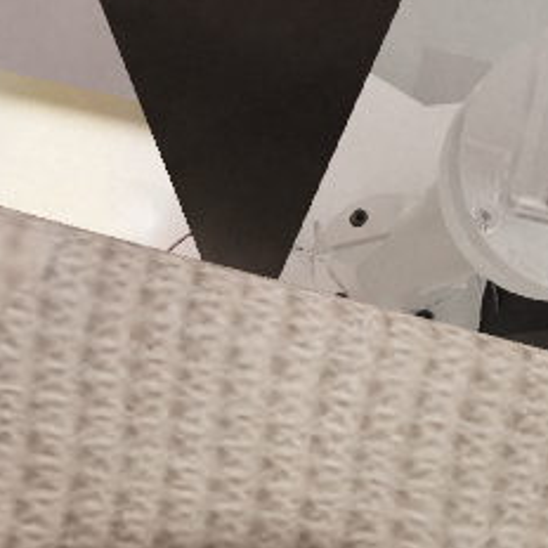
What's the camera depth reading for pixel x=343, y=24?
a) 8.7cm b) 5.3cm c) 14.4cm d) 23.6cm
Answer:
d
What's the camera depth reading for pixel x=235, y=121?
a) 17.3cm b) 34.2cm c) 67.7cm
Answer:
b
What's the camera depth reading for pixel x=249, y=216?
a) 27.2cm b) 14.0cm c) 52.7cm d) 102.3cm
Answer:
c
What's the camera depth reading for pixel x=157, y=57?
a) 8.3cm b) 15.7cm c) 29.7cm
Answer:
c
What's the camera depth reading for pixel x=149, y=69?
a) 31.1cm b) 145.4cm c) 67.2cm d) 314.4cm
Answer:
a
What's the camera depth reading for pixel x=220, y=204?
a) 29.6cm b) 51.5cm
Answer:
b
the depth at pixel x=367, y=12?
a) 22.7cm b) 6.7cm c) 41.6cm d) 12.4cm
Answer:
a
